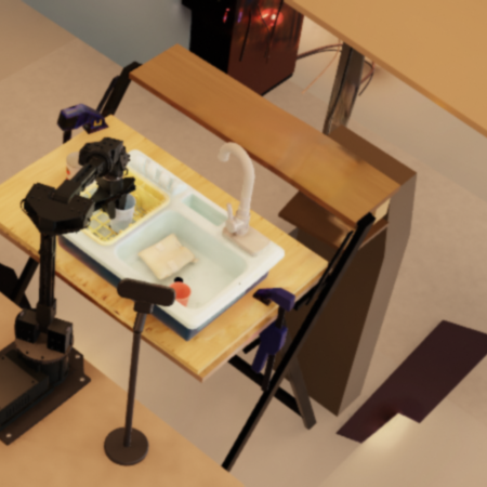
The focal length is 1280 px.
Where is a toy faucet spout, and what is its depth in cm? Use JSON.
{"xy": [223, 155], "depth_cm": 233.2}
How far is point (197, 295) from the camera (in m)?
2.364
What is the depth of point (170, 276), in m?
2.391
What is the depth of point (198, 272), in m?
2.405
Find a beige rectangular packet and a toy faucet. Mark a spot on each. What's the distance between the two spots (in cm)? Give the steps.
Beige rectangular packet: pixel (169, 254), depth ≈ 240.2 cm
Toy faucet: pixel (252, 245), depth ≈ 237.7 cm
Offset across the image ≈ 15.7 cm
Depth offset = 240.2 - 237.7 = 2.5 cm
Total distance = sqrt(offset across the image^2 + depth offset^2) = sqrt(15.7^2 + 2.5^2) = 15.9 cm
